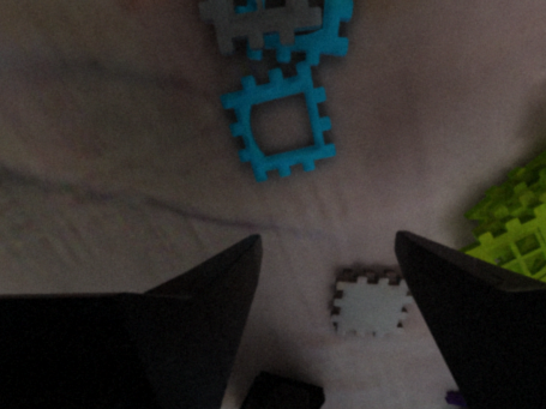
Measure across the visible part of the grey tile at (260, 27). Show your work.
True span ≈ 4.8 cm
Edge pixels: (215, 27), (321, 27)
Span in pixels = 321 − 215 = 106 px
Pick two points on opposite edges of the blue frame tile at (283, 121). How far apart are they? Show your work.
True span ≈ 4.8 cm
Edge pixels: (232, 135), (317, 112)
Span in pixels = √((317 − 232)² + (135 − 112)²) = 88 px
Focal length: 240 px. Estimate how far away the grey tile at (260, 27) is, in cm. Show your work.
Depth = focal length × true span ÷ span in pixels = 240 × 4.8 ÷ 106 = 10.9 cm
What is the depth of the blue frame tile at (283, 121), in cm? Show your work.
Depth = focal length × true span ÷ span in pixels = 240 × 4.8 ÷ 88 = 13.1 cm
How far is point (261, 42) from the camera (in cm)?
11.3
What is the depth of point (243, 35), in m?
0.112
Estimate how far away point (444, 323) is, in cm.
7.7
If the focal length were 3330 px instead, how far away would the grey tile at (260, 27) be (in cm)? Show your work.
Depth = focal length × true span ÷ span in pixels = 3330 × 4.8 ÷ 106 = 150.8 cm
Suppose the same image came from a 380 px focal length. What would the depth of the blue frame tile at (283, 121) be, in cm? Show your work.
Depth = focal length × true span ÷ span in pixels = 380 × 4.8 ÷ 88 = 20.7 cm
